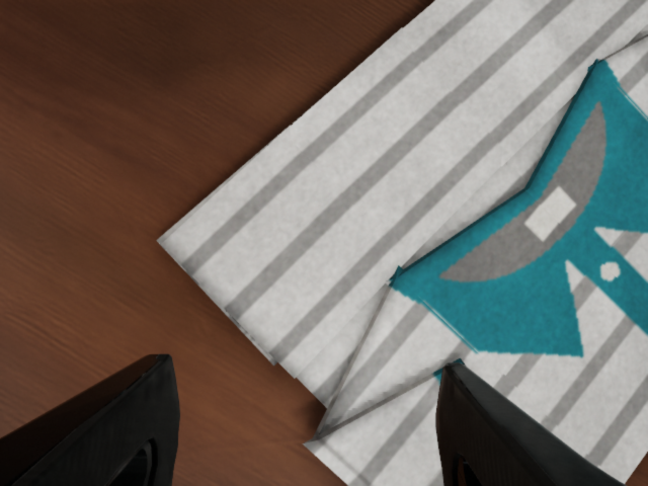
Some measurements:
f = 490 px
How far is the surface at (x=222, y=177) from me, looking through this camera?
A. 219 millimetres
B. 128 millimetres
A
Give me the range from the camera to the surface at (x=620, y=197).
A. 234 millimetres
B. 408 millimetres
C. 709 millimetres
A
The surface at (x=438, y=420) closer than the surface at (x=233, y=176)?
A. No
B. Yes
B
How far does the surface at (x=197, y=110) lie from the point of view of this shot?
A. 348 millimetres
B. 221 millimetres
B
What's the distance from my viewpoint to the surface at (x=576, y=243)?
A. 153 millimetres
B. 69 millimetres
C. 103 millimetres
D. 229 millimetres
D
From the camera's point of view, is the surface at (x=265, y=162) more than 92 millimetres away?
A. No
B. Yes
B
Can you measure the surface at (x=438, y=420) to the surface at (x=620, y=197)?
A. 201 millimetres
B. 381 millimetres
A
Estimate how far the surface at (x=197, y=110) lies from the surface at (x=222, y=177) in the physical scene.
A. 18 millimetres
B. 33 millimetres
B
